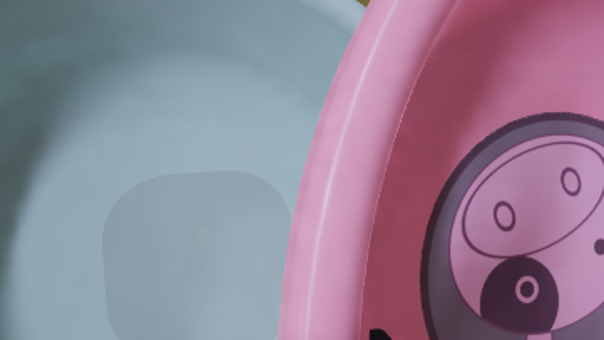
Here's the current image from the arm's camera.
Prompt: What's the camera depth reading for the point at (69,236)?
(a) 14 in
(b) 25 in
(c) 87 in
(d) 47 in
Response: (a)

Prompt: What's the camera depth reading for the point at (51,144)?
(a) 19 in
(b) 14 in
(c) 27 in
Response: (b)

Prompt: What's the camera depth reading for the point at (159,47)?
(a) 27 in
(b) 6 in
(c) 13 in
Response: (c)

